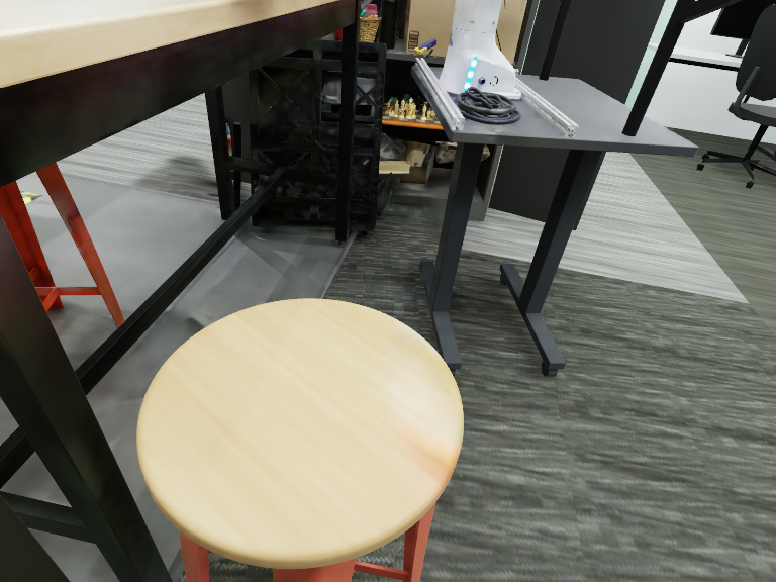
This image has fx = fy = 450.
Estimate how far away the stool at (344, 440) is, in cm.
43.1
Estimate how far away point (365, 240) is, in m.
2.07
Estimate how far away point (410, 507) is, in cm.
39.2
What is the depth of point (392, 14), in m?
1.82
